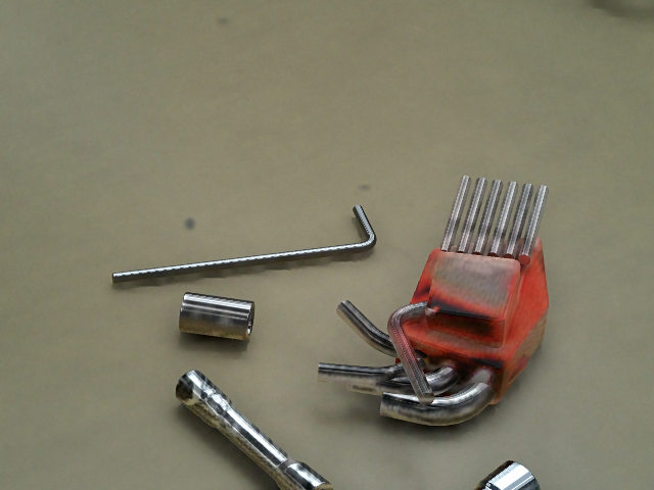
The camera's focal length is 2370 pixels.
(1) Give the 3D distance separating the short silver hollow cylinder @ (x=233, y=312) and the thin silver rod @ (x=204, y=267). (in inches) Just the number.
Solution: 1.6
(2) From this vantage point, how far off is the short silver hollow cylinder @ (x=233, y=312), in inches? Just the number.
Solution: 31.6
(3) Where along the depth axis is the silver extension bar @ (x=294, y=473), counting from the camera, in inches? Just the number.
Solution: 29.1
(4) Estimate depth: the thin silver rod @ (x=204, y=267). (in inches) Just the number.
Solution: 32.9
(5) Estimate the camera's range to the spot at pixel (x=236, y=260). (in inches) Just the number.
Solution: 33.1
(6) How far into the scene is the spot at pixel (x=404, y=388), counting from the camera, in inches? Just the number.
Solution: 30.6
